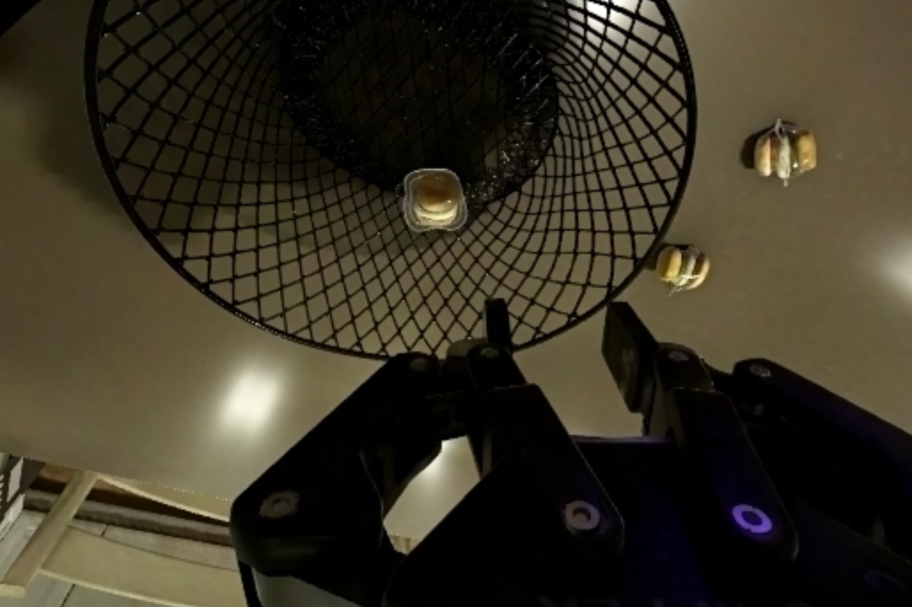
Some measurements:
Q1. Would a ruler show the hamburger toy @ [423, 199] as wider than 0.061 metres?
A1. No

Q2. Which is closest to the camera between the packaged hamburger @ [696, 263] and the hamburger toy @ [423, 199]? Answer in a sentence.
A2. Measured from the camera, the closer of the packaged hamburger @ [696, 263] and the hamburger toy @ [423, 199] is the hamburger toy.

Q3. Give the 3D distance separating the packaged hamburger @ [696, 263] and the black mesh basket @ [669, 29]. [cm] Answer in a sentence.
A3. The packaged hamburger @ [696, 263] and the black mesh basket @ [669, 29] sit about 19.1 centimetres from each other.

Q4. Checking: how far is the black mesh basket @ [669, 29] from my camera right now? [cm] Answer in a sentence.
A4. From where the picture was taken, the black mesh basket @ [669, 29] is about 13.9 centimetres away.

